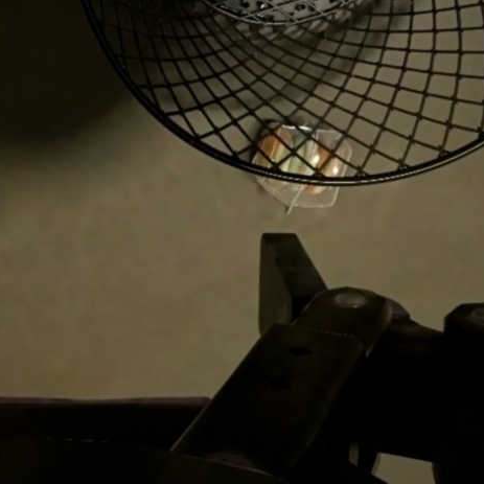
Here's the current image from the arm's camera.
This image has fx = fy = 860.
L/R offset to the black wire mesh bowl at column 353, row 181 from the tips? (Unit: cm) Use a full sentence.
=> The arm's lateral step to align the jaws with the black wire mesh bowl at column 353, row 181 is 7.6 cm right.
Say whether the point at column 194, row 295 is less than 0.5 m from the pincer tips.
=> Yes
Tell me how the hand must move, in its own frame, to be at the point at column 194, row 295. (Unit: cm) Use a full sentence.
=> Move the gripper 3.5 cm right, 8.7 cm down and 21.4 cm forward.
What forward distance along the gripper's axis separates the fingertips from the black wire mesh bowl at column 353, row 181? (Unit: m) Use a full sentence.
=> Along where the gripper points, the separation between its tips and the black wire mesh bowl at column 353, row 181 is 0.095 m.
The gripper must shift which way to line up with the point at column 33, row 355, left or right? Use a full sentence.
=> Horizontally, the point at column 33, row 355 is offset from the gripper to the left.
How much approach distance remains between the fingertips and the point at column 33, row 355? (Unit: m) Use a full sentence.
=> Measured along the approach axis, the fingertips are short of the point at column 33, row 355 by 0.218 m.
